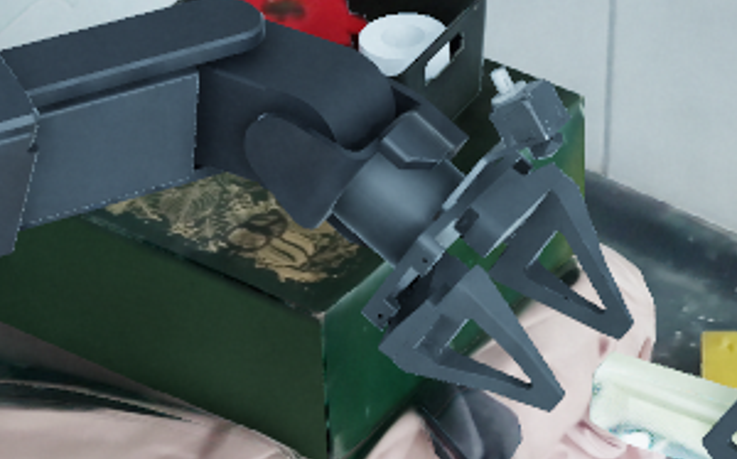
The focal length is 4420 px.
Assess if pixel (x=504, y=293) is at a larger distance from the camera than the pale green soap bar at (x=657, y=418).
Yes

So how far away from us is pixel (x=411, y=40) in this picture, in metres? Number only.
2.43

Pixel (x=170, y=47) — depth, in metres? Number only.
2.14

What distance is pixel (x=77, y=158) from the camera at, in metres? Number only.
2.13

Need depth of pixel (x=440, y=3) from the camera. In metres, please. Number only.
2.45

